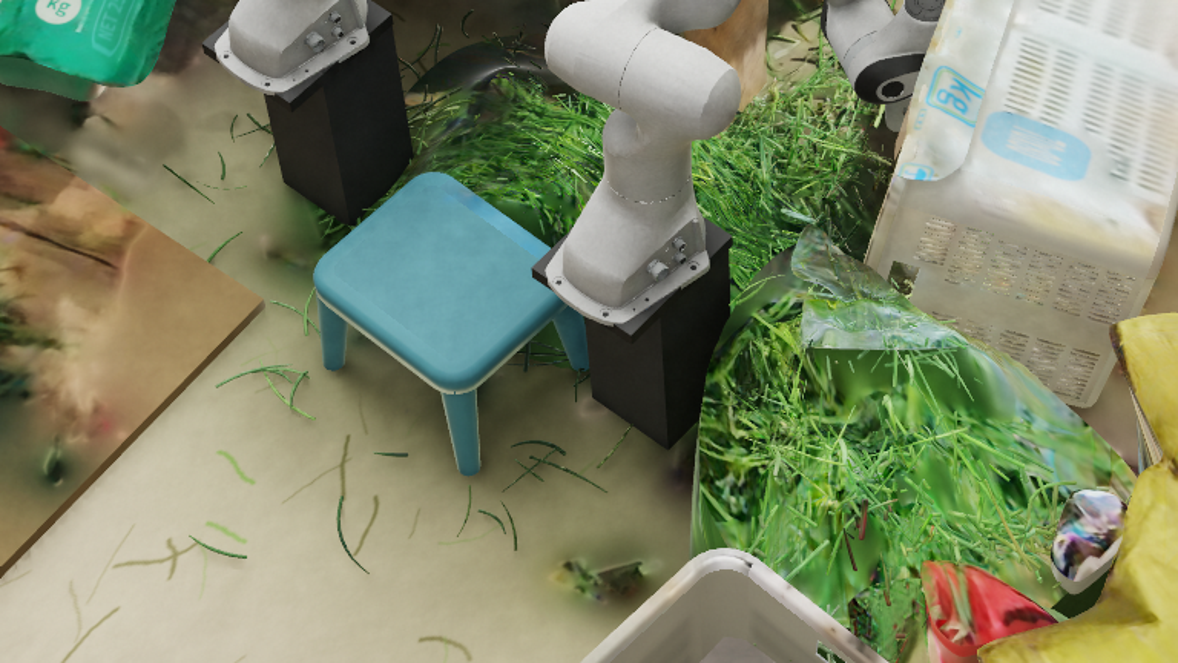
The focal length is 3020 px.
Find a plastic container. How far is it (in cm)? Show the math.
Location: (962, 75)
Edges: (917, 76), (983, 96)
Size in pixels = √((983 - 917)² + (96 - 76)²) = 69 px
Physical size ≈ 9.0 cm
Depth = focal length · physical size / size in pixels = 3020 · 9.0 / 69 = 393.9 cm
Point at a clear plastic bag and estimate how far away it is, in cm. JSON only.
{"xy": [827, 335], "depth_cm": 384.4}
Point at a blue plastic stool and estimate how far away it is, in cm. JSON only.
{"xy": [468, 301], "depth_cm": 408.3}
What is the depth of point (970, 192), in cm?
386.7
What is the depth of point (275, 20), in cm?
407.5
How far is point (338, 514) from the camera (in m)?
4.15
